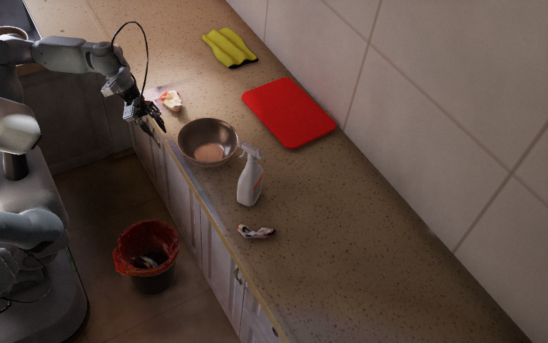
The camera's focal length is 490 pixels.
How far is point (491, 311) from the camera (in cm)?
145.5
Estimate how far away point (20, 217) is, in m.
1.43
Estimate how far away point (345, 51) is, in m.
1.69
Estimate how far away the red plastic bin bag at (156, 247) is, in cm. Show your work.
True span ~ 25.9 cm
Opposite edges: (116, 247), (179, 247)
Apparent span = 179 - 116 = 63 px
Depth = focal length * true span / apparent span = 490 * 25.9 / 63 = 201.4 cm
